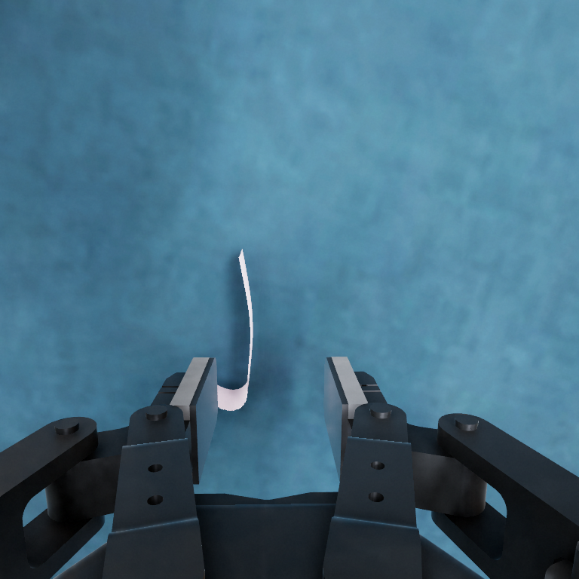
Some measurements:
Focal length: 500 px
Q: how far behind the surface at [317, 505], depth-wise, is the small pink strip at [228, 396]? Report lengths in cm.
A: Looks like 11.8 cm.
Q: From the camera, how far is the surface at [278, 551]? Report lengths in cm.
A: It's 7.5 cm away.
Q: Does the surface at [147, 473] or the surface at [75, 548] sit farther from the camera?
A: The surface at [75, 548] is farther.
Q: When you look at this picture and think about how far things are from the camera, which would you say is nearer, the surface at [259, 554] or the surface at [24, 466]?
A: the surface at [259, 554]
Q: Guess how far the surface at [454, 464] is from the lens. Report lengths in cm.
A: Around 10.8 cm.
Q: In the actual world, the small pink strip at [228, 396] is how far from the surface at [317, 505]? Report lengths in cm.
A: Roughly 12.2 cm in a straight line.
